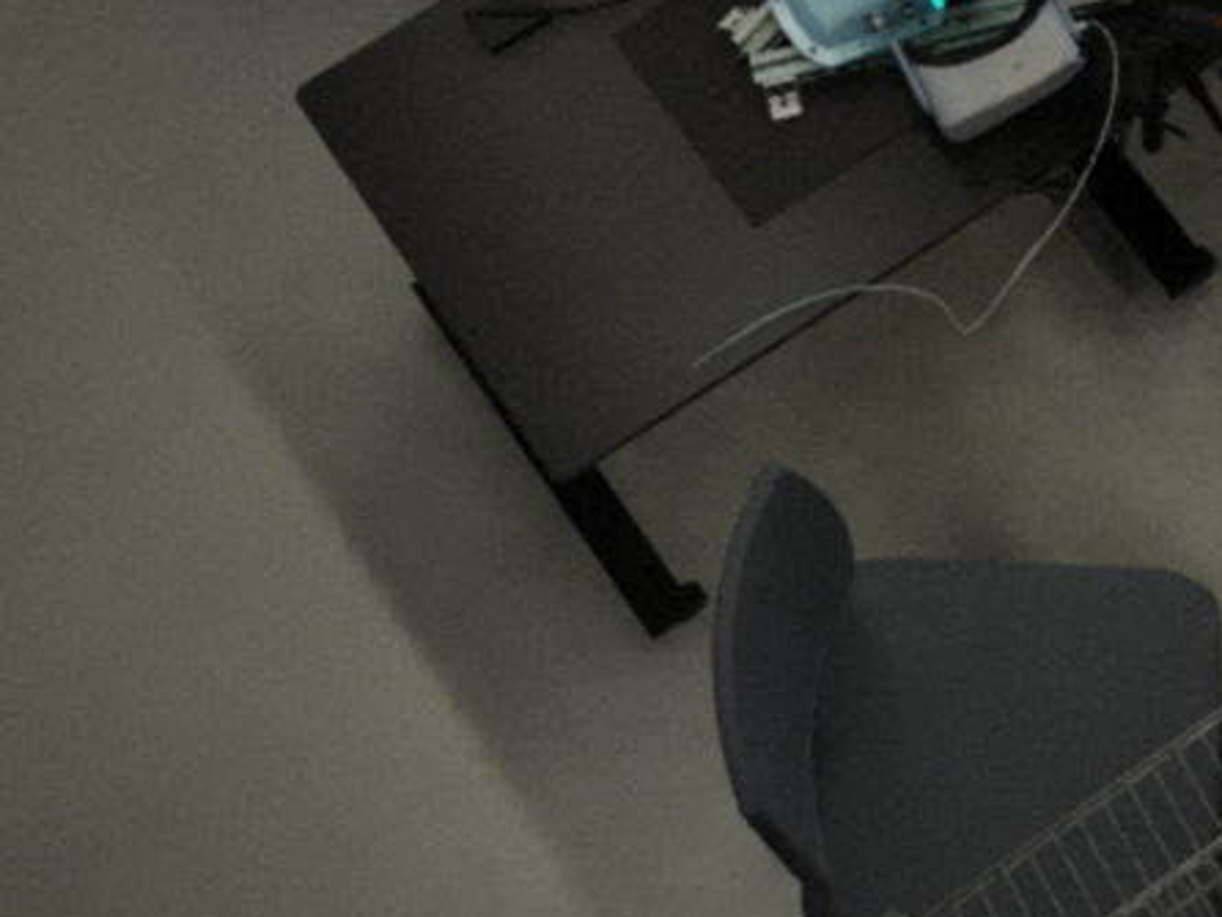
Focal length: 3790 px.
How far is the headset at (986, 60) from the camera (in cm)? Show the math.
True size: about 19.9 cm
Opposite edges: (914, 97), (1070, 19)
Size in pixels = sqrt((1070 - 914)^2 + (97 - 19)^2) = 174 px
Depth = focal length * true size / size in pixels = 3790 * 19.9 / 174 = 433.5 cm
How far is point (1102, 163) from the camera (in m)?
5.14
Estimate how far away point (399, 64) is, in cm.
450.2
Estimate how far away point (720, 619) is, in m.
4.03
